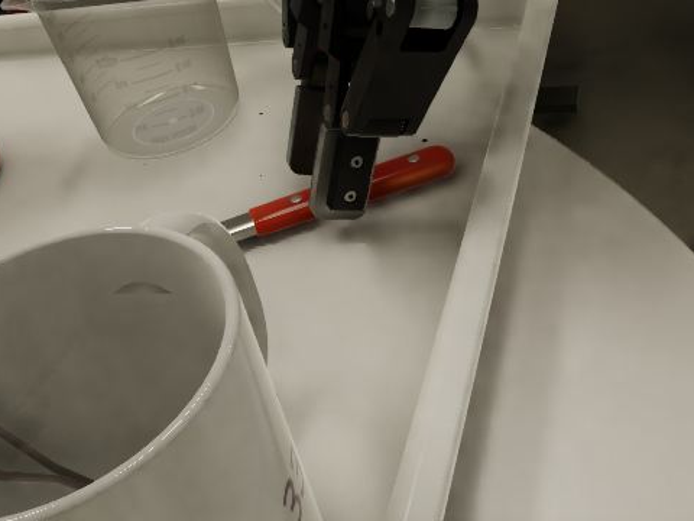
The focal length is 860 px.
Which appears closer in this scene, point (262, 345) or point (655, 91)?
point (262, 345)

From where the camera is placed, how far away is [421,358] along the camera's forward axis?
276mm

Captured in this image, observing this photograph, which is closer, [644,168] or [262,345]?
[262,345]

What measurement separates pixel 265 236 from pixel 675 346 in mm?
158

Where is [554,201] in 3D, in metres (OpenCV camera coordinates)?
(0.080, -0.022, 0.333)

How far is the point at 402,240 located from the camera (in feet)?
1.063

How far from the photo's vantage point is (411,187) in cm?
34.5

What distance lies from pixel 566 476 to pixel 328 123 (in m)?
0.141

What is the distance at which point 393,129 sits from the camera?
285mm

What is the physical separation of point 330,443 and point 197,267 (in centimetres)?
9.2

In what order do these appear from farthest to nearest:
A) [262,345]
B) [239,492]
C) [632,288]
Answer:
[632,288]
[262,345]
[239,492]

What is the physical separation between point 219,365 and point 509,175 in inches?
6.81

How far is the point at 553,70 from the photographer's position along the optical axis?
6.037 feet

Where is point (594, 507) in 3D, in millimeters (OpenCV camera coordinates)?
(66, 66, 231)

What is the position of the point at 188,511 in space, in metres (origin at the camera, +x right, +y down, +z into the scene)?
(-0.028, 0.045, 0.152)

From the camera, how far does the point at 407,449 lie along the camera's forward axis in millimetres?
221

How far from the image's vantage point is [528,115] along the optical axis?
328mm

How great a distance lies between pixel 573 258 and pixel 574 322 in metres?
0.032

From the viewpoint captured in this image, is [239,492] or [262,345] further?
[262,345]

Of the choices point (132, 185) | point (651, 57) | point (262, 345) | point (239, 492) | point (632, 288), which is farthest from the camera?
point (651, 57)

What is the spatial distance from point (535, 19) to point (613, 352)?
0.568 ft

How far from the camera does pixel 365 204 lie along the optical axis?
1.055 ft

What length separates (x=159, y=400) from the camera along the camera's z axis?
0.232 metres
